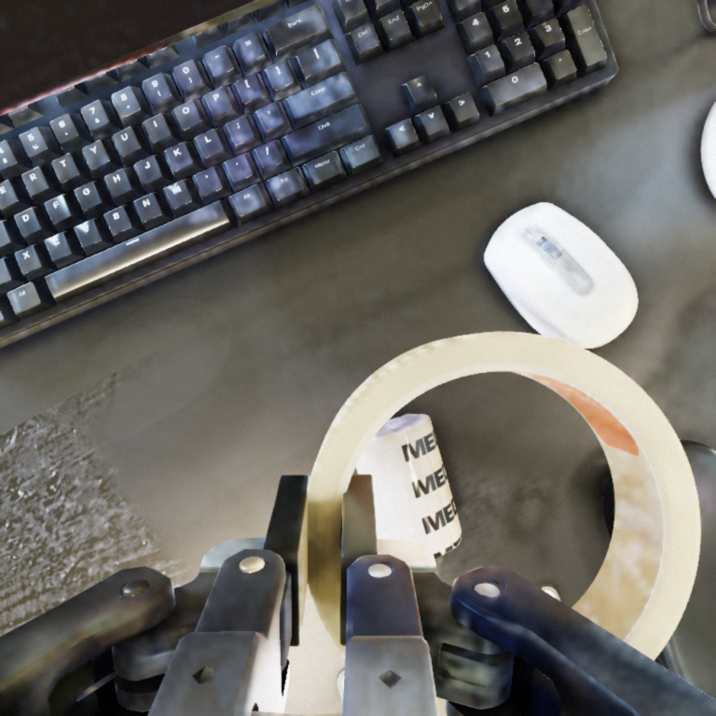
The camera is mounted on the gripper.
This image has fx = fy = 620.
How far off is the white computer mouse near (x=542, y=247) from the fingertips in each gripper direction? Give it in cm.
11.6 right, 4.5 up, 22.8 forward
